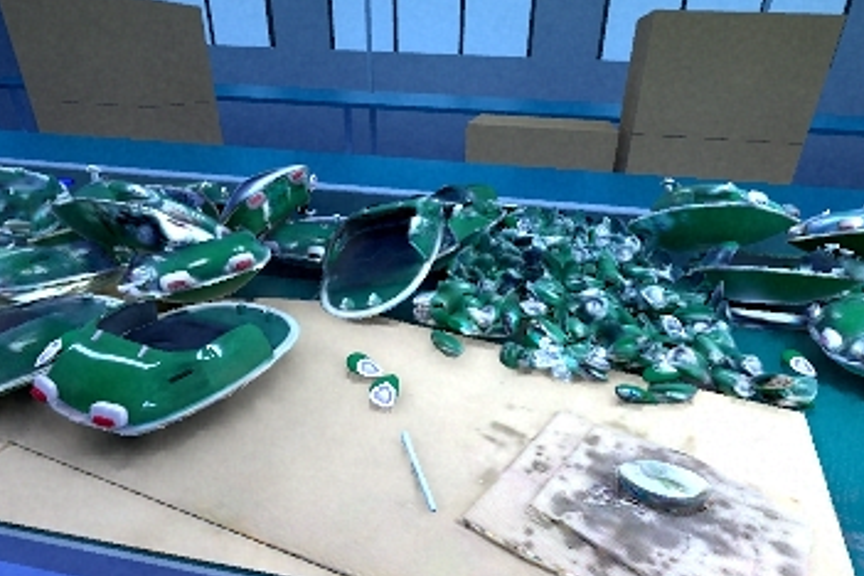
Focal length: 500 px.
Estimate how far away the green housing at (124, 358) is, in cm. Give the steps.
True size ~ 14.2 cm
Edge pixels: (49, 346), (253, 379)
Apparent size = sqrt((253 - 49)**2 + (379 - 346)**2) = 207 px
Distance from the camera = focal length * true size / apparent size = 500 * 14.2 / 207 = 34.3 cm
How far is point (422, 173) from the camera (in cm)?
121.2
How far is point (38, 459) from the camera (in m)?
0.328
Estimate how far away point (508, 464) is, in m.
0.338
